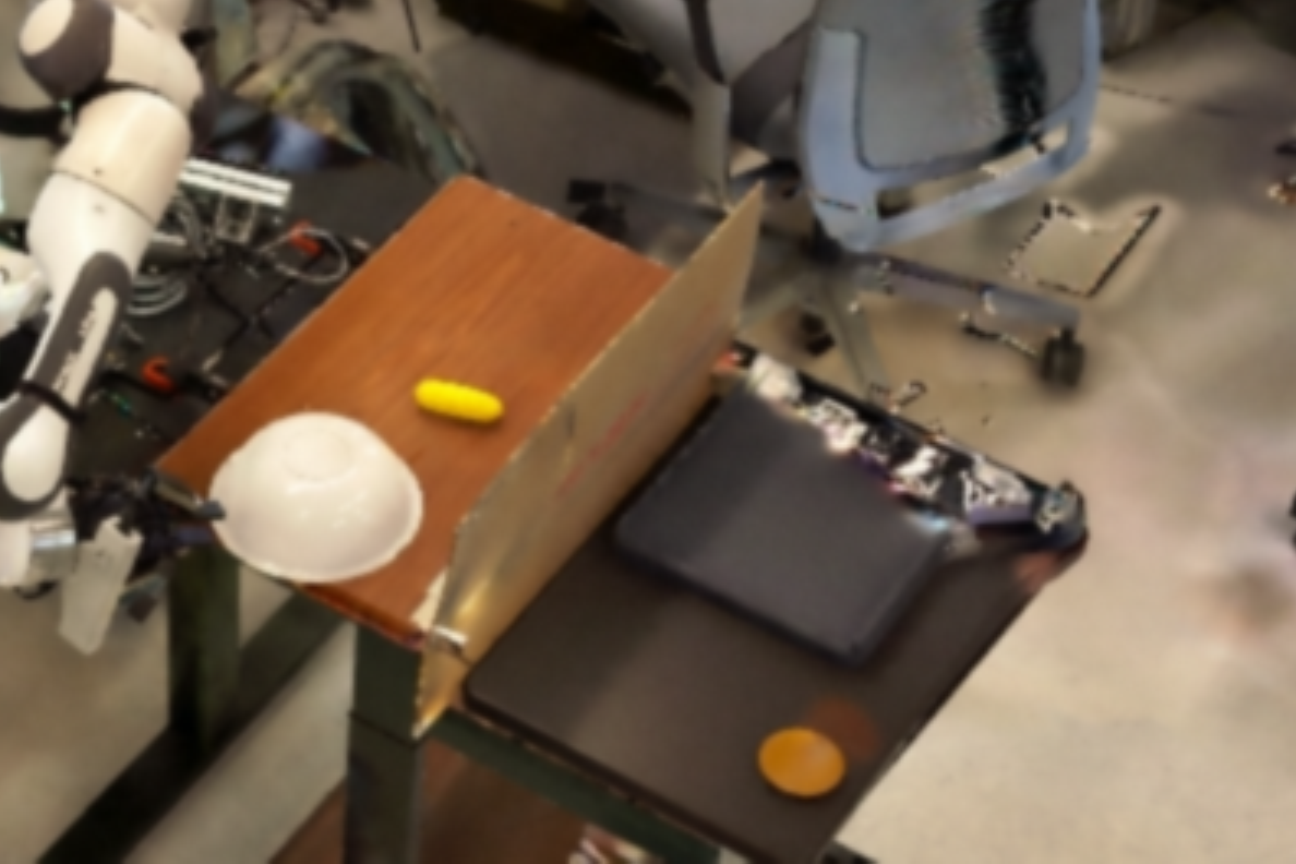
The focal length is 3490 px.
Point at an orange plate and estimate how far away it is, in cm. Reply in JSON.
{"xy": [800, 757], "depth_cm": 331.6}
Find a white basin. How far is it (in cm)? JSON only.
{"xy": [296, 508], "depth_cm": 334.5}
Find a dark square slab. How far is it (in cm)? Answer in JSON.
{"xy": [829, 538], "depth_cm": 352.2}
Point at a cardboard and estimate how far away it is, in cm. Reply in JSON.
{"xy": [531, 492], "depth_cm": 334.0}
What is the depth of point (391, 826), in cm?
355.8
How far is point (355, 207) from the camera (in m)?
3.850
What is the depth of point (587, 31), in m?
5.156
